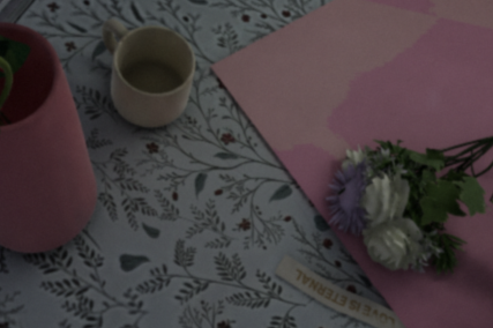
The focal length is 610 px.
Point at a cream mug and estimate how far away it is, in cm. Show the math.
Location: (152, 62)
Edge pixels: (136, 124), (152, 25)
Apparent size = √((152 - 136)² + (124 - 25)²) = 100 px
Actual size ≈ 11.5 cm
Depth = focal length × actual size / apparent size = 610 × 11.5 / 100 = 70.2 cm
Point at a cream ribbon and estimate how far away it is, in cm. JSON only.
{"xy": [308, 285], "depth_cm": 67.0}
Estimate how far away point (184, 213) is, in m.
0.688
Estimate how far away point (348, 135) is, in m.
0.755
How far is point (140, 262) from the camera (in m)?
0.658
